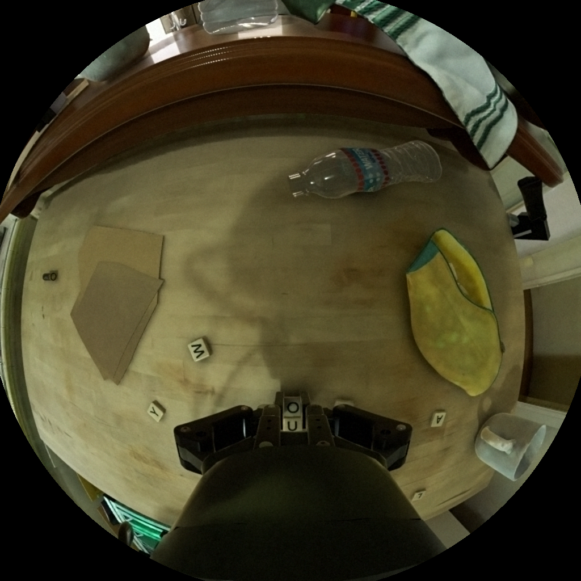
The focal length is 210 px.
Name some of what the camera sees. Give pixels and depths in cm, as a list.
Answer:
- white mug (483, 426): 15.8 cm
- brown paper (123, 315): 18.8 cm
- clear bottle (323, 181): 17.5 cm

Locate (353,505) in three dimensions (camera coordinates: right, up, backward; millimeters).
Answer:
(12, -42, -24)

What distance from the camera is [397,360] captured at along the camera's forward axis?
18.4 cm

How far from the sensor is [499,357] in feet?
0.480

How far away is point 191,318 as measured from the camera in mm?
191

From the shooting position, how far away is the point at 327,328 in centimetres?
19.0

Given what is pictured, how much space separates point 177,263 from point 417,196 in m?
0.297

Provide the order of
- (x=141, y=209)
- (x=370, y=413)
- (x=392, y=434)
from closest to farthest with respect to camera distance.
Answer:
(x=392, y=434), (x=370, y=413), (x=141, y=209)

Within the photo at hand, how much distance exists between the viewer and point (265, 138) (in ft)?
0.736

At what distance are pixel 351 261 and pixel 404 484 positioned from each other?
0.299 meters

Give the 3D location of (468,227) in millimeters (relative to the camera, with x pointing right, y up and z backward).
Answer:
(248, 88, -207)

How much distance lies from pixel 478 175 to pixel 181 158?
0.490m

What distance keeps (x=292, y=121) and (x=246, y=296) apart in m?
0.253

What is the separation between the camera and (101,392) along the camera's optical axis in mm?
175

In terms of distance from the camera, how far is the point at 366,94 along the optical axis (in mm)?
107

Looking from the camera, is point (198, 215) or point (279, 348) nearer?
point (279, 348)

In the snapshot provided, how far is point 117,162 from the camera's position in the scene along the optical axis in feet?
0.751

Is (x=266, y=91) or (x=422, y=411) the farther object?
(x=422, y=411)
